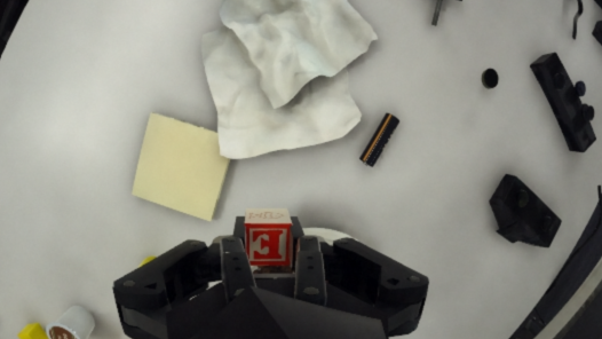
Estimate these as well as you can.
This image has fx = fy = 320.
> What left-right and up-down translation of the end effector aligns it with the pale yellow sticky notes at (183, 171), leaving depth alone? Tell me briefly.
Go 6.9 centimetres left and 2.8 centimetres up.
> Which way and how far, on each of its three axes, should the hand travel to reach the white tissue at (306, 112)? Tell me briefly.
Shift 3.4 centimetres right, 7.7 centimetres up and 6.1 centimetres forward.
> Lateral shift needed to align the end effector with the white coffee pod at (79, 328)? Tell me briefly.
About 20.0 centimetres left.
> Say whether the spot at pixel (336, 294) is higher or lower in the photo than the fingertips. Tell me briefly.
In the photo, the spot at pixel (336, 294) appears lower than the fingertips.
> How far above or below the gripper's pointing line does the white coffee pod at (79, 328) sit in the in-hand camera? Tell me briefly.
Just 14.5 centimetres down.
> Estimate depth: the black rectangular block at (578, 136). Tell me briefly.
Roughly 23.6 centimetres.
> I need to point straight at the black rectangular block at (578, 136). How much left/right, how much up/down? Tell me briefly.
37.0 centimetres right and 7.1 centimetres up should do it.
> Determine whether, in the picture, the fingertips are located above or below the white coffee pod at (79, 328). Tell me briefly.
The fingertips appear above the white coffee pod at (79, 328) in the picture.
